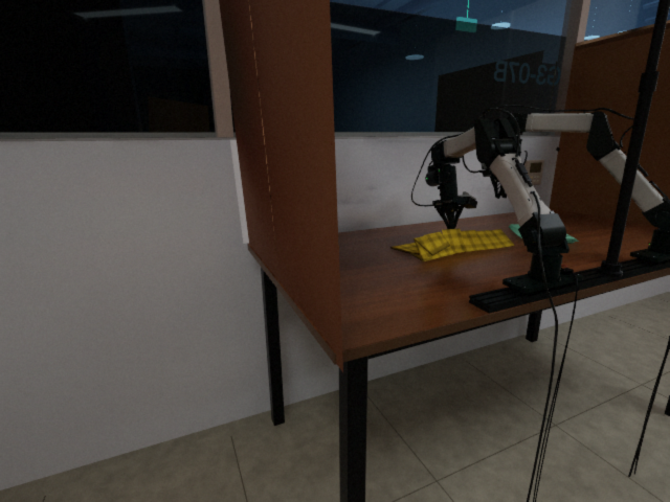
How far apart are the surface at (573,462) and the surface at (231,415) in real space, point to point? roughly 1.29 metres
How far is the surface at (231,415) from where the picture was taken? roughly 1.51 metres
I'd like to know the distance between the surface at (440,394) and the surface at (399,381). roughly 0.20 metres
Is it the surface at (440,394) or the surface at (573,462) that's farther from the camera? the surface at (440,394)
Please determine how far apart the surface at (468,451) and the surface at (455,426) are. roughly 0.13 metres
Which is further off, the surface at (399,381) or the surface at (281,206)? the surface at (399,381)
